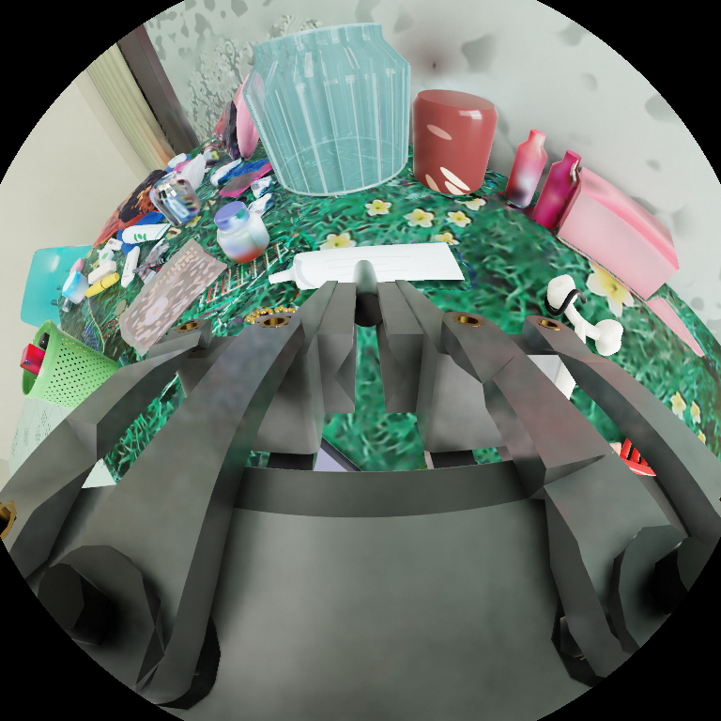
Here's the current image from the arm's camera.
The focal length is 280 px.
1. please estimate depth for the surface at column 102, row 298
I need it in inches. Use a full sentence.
The surface at column 102, row 298 lies at roughly 11.8 inches from the camera.
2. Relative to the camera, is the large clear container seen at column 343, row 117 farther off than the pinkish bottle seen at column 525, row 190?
no
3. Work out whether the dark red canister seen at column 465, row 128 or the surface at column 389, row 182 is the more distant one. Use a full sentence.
When the dark red canister seen at column 465, row 128 and the surface at column 389, row 182 are compared by camera distance, the farther is the surface at column 389, row 182.
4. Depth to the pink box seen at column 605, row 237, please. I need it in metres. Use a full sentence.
The camera is separated from the pink box seen at column 605, row 237 by 0.198 metres.
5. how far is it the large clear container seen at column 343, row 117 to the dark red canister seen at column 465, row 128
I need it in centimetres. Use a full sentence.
The real-world distance between the large clear container seen at column 343, row 117 and the dark red canister seen at column 465, row 128 is approximately 12.0 centimetres.
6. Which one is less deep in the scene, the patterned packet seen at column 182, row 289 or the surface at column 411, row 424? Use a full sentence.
The patterned packet seen at column 182, row 289 and the surface at column 411, row 424 differ in depth, and the closer of them is the surface at column 411, row 424.
